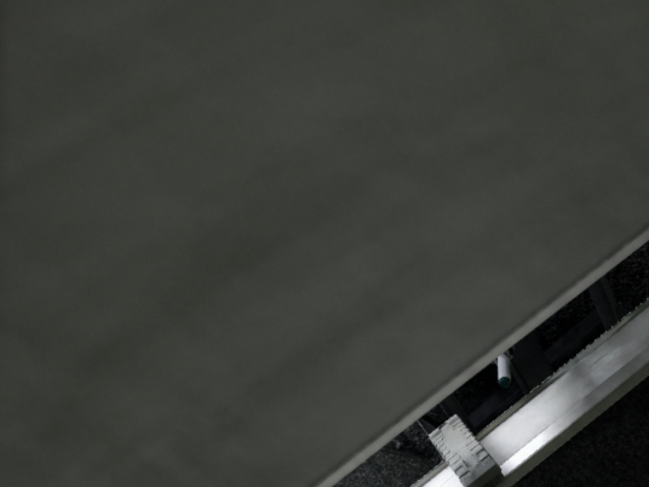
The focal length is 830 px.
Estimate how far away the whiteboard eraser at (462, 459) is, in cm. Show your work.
Actual size ≈ 5.4 cm
Opposite edges: (451, 468), (481, 445)
Size in pixels = √((481 - 451)² + (468 - 445)²) = 38 px
Distance = focal length × actual size / size in pixels = 830 × 5.4 / 38 = 117.9 cm
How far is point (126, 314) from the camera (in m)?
0.81
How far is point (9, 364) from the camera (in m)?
0.78
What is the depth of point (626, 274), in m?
2.23
